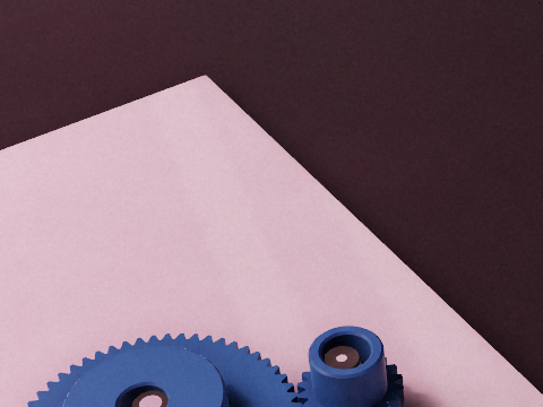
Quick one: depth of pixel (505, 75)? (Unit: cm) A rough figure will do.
39 centimeters
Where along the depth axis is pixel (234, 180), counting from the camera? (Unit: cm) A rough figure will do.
35 centimeters
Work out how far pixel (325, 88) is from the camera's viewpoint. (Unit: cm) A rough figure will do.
39 centimeters
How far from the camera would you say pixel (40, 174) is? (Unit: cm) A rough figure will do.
36 centimeters
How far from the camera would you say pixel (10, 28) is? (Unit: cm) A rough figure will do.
45 centimeters
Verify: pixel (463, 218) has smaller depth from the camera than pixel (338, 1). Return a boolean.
True
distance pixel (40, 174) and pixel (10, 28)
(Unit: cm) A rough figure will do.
11 centimeters
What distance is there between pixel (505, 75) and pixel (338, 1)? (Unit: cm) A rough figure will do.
8 centimeters
